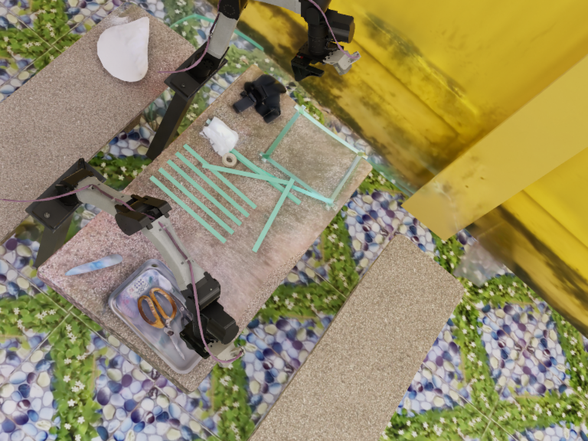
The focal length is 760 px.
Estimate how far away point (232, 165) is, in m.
2.381
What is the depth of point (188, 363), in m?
2.086
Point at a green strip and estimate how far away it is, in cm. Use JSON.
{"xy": [205, 192], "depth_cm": 231.5}
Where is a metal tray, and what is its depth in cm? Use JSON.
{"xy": [164, 347], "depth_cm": 208.2}
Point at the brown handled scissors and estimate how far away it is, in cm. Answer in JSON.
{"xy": [173, 338], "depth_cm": 209.0}
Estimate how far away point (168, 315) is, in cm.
212.2
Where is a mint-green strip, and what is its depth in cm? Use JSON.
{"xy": [168, 177], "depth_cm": 228.7}
